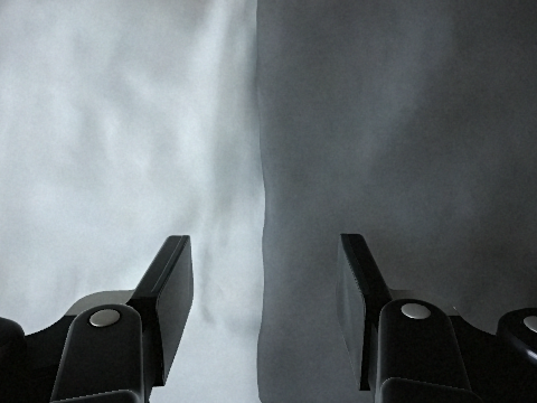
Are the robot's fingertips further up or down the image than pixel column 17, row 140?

In the image, the robot's fingertips appear further down.

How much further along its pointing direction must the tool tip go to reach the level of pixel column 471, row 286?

5.3 centimetres.

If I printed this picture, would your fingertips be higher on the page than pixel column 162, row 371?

Yes.

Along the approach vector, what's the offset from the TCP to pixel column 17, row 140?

Pixel column 17, row 140: 6.5 centimetres.

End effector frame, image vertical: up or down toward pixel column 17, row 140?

It has to go up to point at pixel column 17, row 140.

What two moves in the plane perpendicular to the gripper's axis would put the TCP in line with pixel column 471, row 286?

The in-plane displacement from the gripper axis to pixel column 471, row 286 amounts to 9.3 centimetres right and 3.6 centimetres down.

